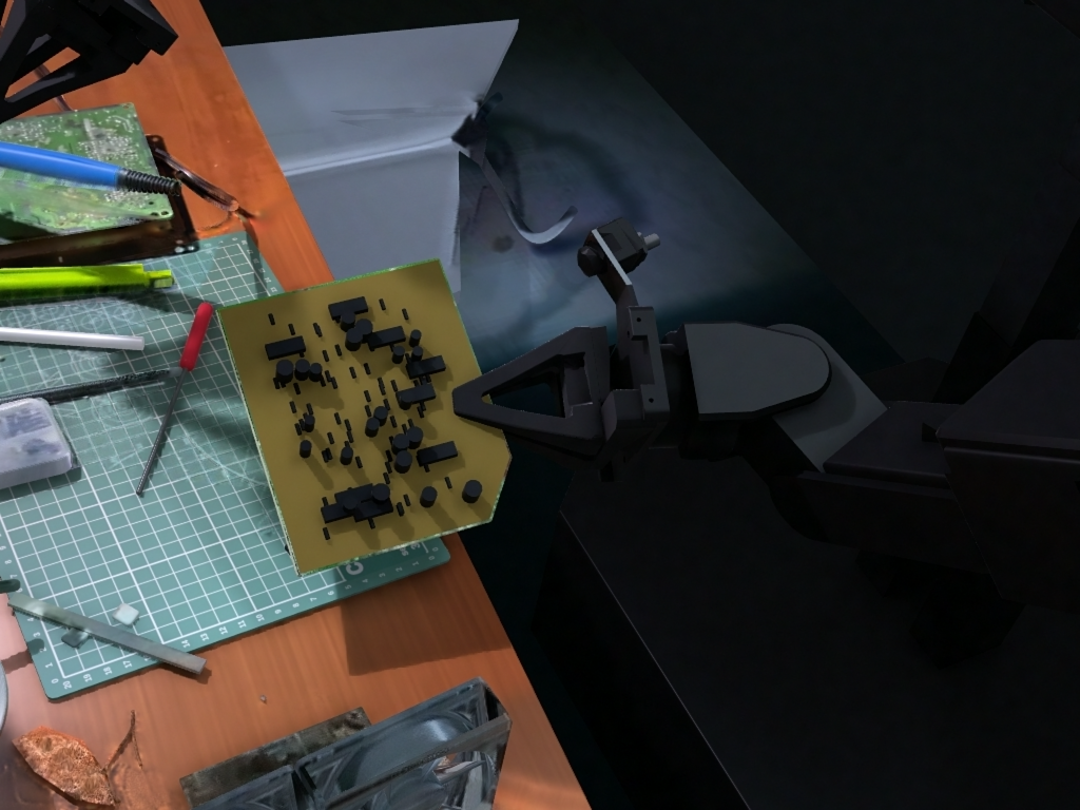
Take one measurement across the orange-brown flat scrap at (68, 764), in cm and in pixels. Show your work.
Physical size: about 2.4 cm
Opposite edges: (54, 785), (84, 742)
Size in the image = sqrt((84 - 54)^2 + (785 - 742)^2) = 52 px
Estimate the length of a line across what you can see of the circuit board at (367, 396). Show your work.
Physical size: about 15.1 cm
Opposite edges: (332, 281), (412, 544)
Size in the image = sqrt((412 - 332)^2 + (544 - 281)^2) = 275 px
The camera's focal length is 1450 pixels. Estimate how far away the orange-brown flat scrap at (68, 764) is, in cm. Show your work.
Depth = focal length * physical size / size in the image = 1450 * 2.4 / 52 = 66.9 cm
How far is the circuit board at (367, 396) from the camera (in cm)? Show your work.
Depth = focal length * physical size / size in the image = 1450 * 15.1 / 275 = 79.6 cm
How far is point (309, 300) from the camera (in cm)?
77.3
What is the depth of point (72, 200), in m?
0.914
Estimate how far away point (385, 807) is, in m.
0.614
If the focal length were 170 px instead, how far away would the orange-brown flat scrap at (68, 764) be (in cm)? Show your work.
Depth = focal length * physical size / size in the image = 170 * 2.4 / 52 = 7.8 cm
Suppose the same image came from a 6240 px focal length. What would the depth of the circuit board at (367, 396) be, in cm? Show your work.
Depth = focal length * physical size / size in the image = 6240 * 15.1 / 275 = 342.6 cm
